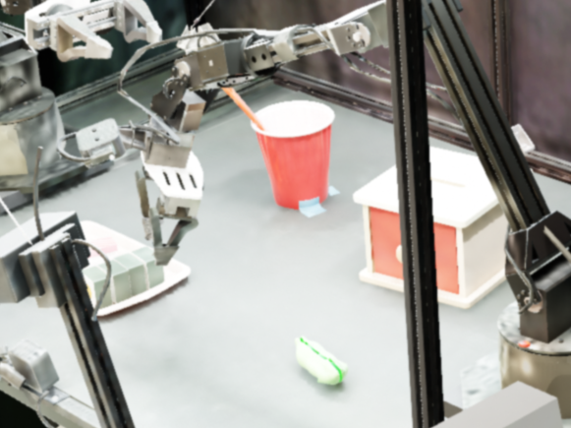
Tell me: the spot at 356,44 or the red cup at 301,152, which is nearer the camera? Looking at the spot at 356,44 and the red cup at 301,152, the camera sits closer to the spot at 356,44.
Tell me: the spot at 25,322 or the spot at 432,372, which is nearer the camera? Looking at the spot at 25,322 and the spot at 432,372, the camera sits closer to the spot at 432,372.
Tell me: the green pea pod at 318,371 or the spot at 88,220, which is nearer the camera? Looking at the green pea pod at 318,371 and the spot at 88,220, the camera sits closer to the green pea pod at 318,371.
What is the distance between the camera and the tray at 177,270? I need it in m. The tray at 177,270 is at a depth of 2.52 metres.
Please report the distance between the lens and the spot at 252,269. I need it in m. The distance from the camera to the spot at 252,269 comes out to 2.52 metres.
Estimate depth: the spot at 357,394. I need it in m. Relative to the camera, the spot at 357,394 sits at a depth of 2.25 metres.
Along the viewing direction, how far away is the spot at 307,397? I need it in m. In camera coordinates, the spot at 307,397 has a depth of 2.25 metres.
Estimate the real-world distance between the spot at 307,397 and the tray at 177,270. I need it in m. The 3D distance between the spot at 307,397 and the tray at 177,270 comes to 0.33 metres.
